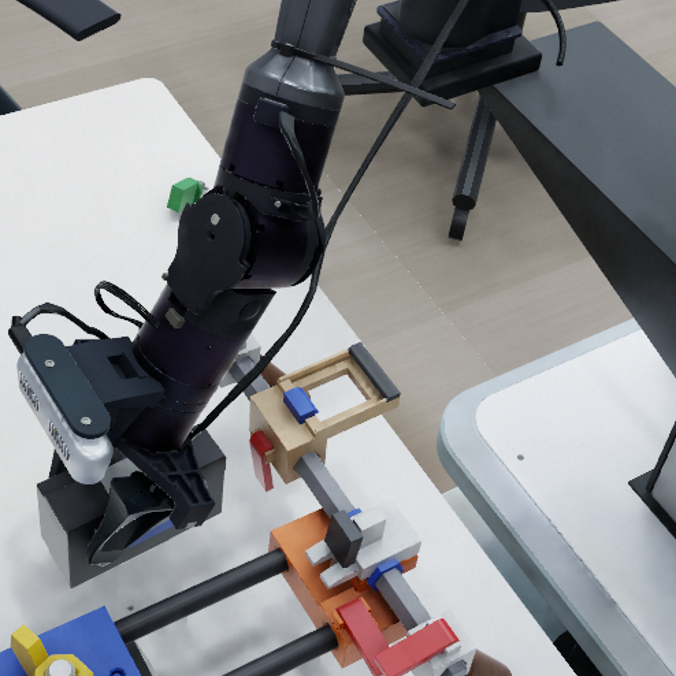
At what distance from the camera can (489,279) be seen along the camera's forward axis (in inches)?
87.97

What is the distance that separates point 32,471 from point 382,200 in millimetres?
1410

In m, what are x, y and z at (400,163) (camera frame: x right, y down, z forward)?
(0.110, -0.308, 2.403)

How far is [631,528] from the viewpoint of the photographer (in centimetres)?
134.9

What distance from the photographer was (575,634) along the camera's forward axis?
130.7 cm

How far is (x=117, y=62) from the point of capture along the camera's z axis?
250.6cm

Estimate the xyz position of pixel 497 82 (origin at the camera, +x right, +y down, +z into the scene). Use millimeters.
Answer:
(131, -209, 1109)

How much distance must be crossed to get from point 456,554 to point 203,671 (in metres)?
0.198

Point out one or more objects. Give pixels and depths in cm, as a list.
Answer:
- clamp handle (446, 646): 79.7 cm

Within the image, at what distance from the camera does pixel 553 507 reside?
53.39 inches

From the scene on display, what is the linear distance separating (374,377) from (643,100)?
37.9 centimetres

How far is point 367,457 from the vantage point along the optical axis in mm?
1036

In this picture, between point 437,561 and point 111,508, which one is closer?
point 111,508

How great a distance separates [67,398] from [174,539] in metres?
0.245

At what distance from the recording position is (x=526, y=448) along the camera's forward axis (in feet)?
4.595

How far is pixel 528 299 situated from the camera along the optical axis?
7.268 ft
